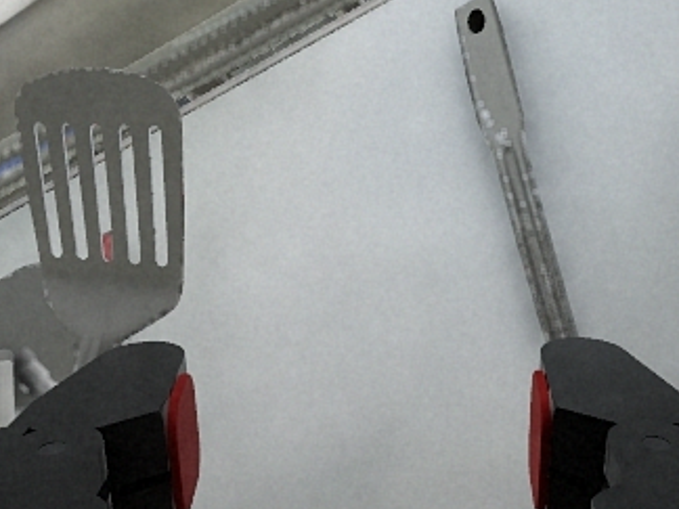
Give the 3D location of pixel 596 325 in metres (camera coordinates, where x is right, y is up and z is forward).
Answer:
(0.107, -0.030, 0.303)

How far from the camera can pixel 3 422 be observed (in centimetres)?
45.1

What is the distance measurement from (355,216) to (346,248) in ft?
0.060

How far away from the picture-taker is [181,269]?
0.303m

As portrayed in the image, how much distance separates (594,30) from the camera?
362mm

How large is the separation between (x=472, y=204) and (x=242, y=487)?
17.8 centimetres

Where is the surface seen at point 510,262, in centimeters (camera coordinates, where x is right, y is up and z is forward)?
(7.8, -0.4, 33.6)

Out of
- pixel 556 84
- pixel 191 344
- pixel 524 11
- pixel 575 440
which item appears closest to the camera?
pixel 575 440

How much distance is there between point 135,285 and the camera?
31.2 cm

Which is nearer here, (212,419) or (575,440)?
(575,440)

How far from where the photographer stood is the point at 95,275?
31.8cm

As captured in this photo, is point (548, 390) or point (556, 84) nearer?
point (548, 390)

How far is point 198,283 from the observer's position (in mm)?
444

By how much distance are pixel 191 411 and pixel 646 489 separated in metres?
0.125

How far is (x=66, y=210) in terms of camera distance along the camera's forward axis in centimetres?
31.6

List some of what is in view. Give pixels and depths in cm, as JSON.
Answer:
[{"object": "slotted turner", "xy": [95, 283], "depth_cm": 31.8}]

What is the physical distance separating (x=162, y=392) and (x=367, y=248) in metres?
0.201

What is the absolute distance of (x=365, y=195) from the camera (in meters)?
0.400
